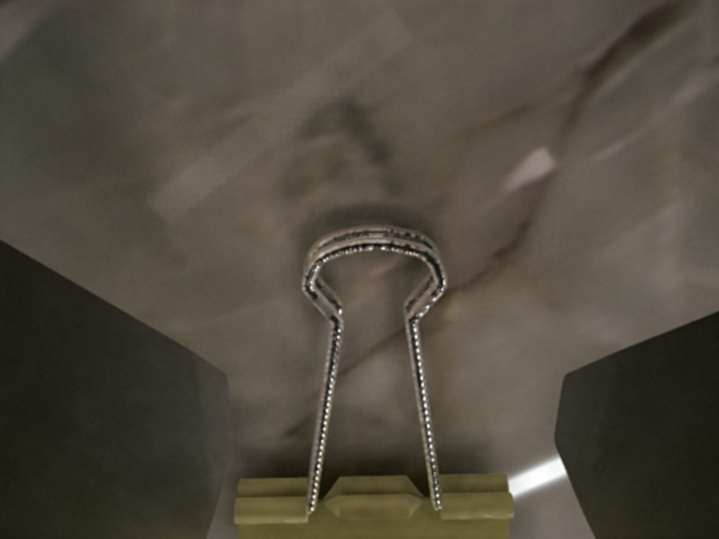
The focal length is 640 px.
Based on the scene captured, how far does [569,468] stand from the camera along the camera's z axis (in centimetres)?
8.5

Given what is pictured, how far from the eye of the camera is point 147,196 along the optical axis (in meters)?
0.087

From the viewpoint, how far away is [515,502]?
13.0cm

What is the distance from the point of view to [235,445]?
0.387 feet

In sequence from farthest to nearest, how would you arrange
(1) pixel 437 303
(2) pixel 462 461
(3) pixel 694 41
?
(2) pixel 462 461 > (1) pixel 437 303 > (3) pixel 694 41

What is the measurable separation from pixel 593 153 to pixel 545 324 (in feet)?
0.097

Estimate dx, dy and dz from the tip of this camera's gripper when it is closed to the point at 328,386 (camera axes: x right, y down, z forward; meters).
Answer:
(-0.010, -0.001, 0.008)

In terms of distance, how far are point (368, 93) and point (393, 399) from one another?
0.055 meters

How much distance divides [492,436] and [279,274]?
0.172 feet

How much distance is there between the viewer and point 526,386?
110 millimetres

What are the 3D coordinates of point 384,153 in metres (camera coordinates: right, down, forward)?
(0.003, -0.015, 0.084)

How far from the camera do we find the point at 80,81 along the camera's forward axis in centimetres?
7.7

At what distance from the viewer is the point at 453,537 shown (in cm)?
11.6

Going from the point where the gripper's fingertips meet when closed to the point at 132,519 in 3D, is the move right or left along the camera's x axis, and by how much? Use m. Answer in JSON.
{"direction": "left", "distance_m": 0.024}

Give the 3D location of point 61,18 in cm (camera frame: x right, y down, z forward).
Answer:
(-3.4, -2.9, 7.3)

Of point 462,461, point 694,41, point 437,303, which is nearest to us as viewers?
point 694,41

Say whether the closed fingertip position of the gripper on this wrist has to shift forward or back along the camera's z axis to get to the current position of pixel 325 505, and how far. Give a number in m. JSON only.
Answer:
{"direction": "forward", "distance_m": 0.025}

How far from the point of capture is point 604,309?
10.0 centimetres

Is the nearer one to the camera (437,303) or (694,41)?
(694,41)

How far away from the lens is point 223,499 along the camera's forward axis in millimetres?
128

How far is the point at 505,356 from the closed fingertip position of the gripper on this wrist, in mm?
26

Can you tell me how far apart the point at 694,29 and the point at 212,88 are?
0.189 ft

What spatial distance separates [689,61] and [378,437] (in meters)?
0.078

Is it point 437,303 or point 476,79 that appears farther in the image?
point 437,303

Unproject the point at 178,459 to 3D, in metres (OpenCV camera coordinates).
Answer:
(-0.019, 0.019, 0.065)

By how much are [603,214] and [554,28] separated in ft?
0.092
